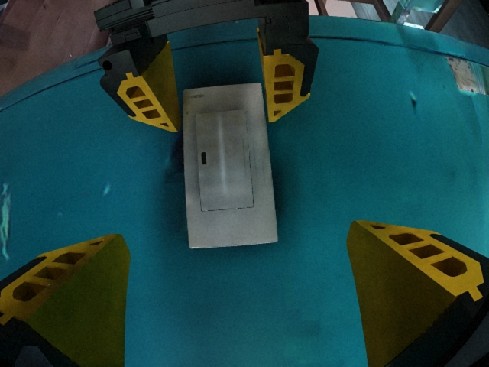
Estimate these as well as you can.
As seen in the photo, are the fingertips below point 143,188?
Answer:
yes
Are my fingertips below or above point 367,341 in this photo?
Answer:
above
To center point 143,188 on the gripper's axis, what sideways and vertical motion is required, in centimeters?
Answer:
left 7.8; down 3.6
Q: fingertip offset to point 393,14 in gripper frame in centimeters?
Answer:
right 18.1; up 13.1; forward 18.5
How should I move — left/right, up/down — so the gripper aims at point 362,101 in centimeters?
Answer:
right 11.2; up 3.2
